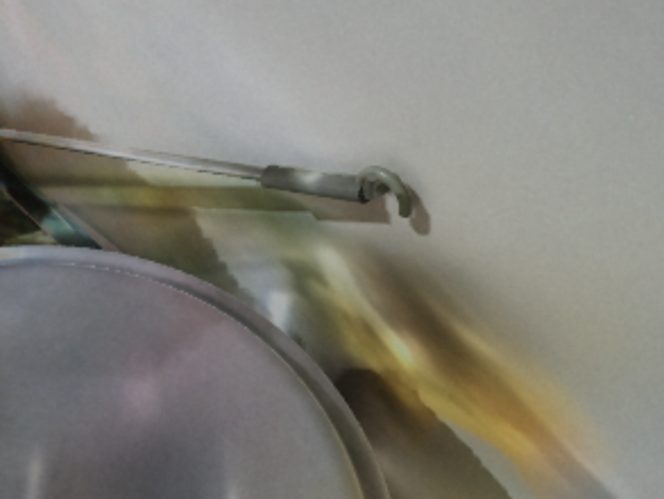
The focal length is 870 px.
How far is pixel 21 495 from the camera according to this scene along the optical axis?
0.890ft

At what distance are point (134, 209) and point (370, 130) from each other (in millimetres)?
238

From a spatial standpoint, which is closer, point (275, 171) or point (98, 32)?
point (275, 171)

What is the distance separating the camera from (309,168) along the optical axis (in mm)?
362

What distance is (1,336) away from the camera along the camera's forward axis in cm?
30.1

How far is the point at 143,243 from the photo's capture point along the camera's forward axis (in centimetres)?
54.8

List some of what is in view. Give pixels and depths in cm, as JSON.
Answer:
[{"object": "long thin metal rod", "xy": [293, 180], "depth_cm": 35.9}]

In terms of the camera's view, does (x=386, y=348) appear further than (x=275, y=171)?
Yes

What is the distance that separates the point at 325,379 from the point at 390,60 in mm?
127

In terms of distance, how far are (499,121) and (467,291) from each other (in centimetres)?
8.8

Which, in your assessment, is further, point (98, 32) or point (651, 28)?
point (98, 32)

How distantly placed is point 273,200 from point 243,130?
0.123ft

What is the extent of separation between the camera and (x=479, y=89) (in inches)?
11.06

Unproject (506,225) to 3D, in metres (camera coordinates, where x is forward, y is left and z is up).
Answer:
(0.310, -0.063, 0.009)

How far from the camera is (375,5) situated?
0.292m

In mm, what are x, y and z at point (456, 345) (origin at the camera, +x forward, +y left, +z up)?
(375, -54, -41)

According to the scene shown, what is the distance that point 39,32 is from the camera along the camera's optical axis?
0.479m

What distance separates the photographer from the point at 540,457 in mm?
380
